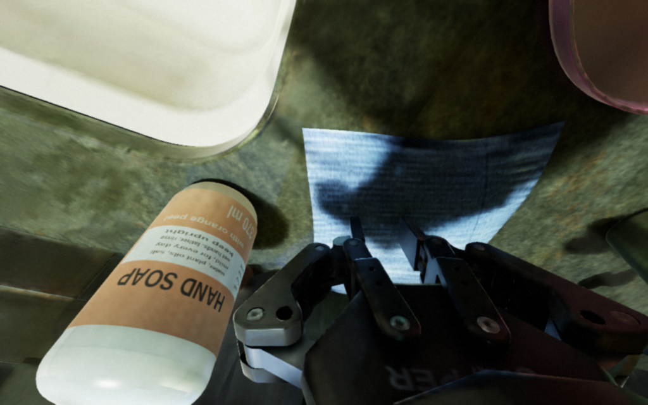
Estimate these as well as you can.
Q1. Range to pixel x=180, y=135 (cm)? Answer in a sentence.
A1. Pixel x=180, y=135 lies at roughly 17.5 cm from the camera.

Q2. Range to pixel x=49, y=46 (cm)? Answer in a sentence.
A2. Pixel x=49, y=46 lies at roughly 16.4 cm from the camera.

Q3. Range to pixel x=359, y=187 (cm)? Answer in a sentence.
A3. Pixel x=359, y=187 lies at roughly 16.7 cm from the camera.

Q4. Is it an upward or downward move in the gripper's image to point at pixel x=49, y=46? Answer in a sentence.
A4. In the camera picture, the jaws need to travel toward pixel x=49, y=46 by going up.

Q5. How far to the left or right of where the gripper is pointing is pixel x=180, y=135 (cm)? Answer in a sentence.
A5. Laterally, pixel x=180, y=135 lies away from the gripper tips by 15.2 cm to the left.

